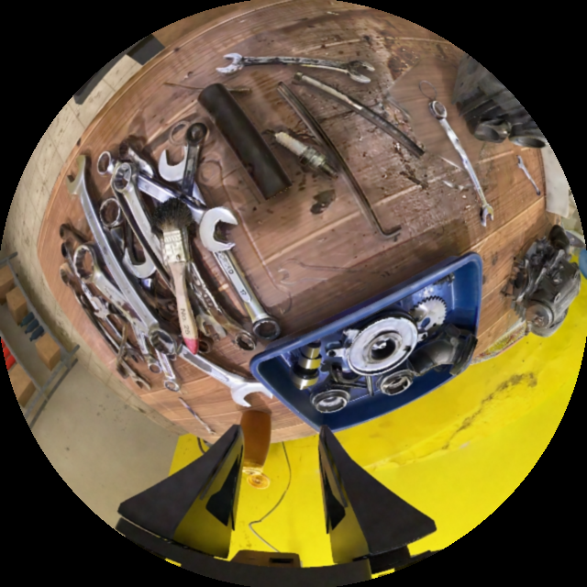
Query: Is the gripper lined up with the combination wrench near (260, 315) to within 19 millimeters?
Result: no
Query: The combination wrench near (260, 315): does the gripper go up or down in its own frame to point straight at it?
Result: It's up in the gripper's frame.
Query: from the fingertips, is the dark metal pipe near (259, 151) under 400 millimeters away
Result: yes
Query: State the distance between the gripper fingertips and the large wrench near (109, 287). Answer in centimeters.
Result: Around 22.4 centimeters to the large wrench near (109, 287).
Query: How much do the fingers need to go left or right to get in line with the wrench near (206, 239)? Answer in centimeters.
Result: Approximately 6.3 centimeters left.
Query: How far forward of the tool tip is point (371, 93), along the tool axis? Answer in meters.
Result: Approximately 0.076 meters.
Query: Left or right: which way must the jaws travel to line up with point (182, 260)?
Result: Left!
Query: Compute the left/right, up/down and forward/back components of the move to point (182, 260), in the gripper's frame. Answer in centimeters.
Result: You'd move 8.9 centimeters left, 9.1 centimeters up and 8.5 centimeters forward.
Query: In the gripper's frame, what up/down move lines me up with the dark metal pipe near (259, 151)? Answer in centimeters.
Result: It's 17.1 centimeters up in the gripper's frame.
